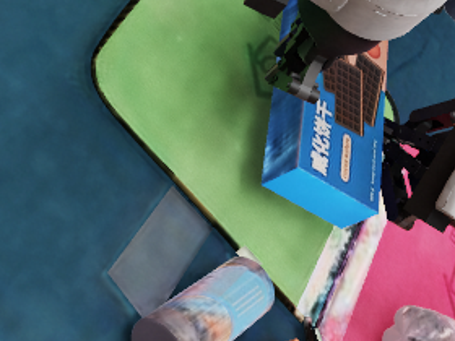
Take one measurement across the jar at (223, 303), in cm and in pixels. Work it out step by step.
Physical size ≈ 5.1 cm
Endpoints: (204, 276), (244, 331)
Apparent size = √((244 - 204)² + (331 - 276)²) = 68 px
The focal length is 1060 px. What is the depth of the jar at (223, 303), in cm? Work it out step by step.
Distance = focal length × physical size / apparent size = 1060 × 5.1 / 68 = 79.5 cm
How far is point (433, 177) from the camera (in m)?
0.797
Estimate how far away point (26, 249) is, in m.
0.754
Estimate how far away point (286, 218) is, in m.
0.936
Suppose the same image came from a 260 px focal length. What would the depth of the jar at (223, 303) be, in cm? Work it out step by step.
Distance = focal length × physical size / apparent size = 260 × 5.1 / 68 = 19.5 cm
